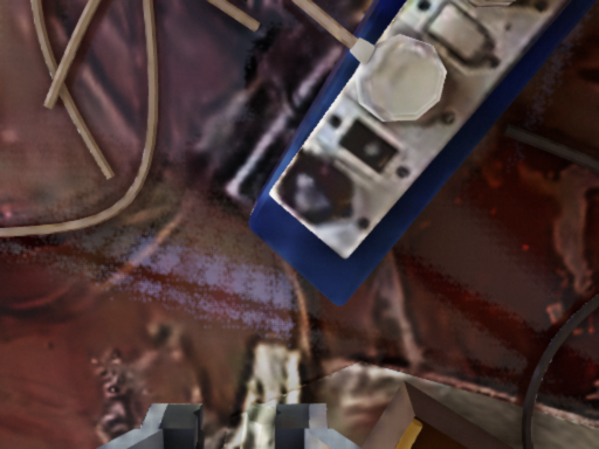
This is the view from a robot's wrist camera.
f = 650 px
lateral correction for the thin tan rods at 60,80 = left
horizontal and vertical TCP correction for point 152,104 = left 2.6 inches, up 3.5 inches
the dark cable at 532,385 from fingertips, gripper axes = right 6.5 inches, down 3.3 inches, forward 8.0 inches
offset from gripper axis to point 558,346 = right 7.0 inches, down 2.3 inches
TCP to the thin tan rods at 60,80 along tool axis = 7.6 inches
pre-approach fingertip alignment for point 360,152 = right 1.9 inches, up 2.7 inches
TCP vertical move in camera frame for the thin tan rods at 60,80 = up
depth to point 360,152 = 12.7 inches
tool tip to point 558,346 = 10.9 inches
